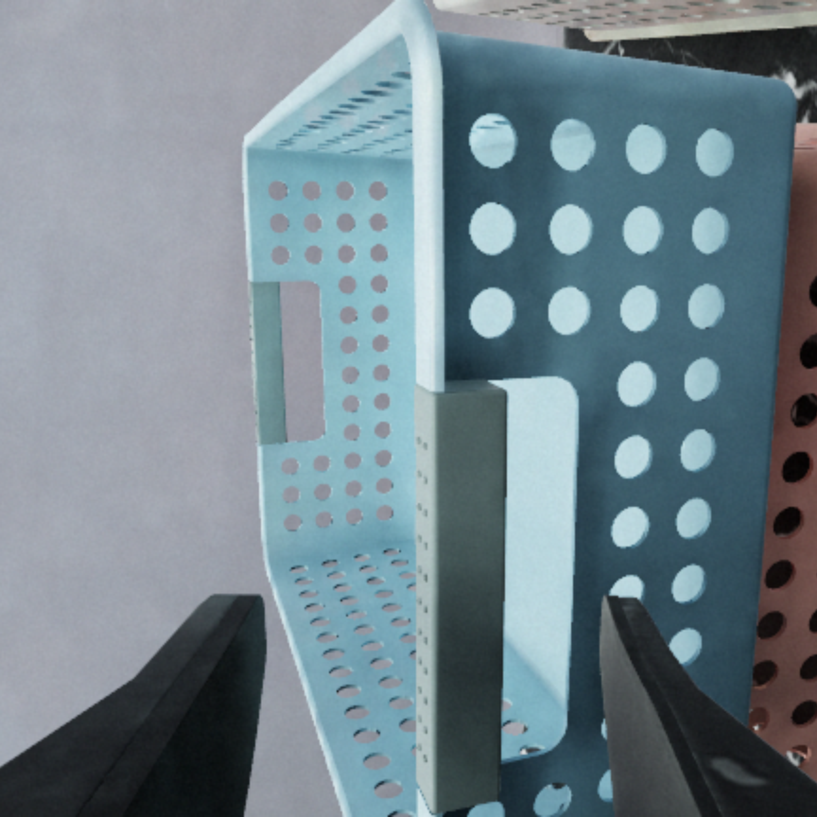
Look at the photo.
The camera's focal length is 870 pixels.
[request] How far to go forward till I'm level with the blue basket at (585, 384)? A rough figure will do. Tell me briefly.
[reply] About 4 cm.
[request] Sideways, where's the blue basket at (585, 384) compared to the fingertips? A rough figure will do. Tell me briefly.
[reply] That's 3 cm right.
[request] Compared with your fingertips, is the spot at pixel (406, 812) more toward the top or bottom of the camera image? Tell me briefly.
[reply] The spot at pixel (406, 812) is closer to the bottom edge than the fingertips.
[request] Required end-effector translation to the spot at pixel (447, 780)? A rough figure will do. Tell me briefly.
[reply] Looks like 0 cm right, 3 cm down and 1 cm forward.
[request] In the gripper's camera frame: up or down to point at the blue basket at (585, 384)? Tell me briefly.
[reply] It's up.
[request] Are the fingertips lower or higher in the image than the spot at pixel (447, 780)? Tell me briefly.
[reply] In the image, the fingertips appear higher than the spot at pixel (447, 780).
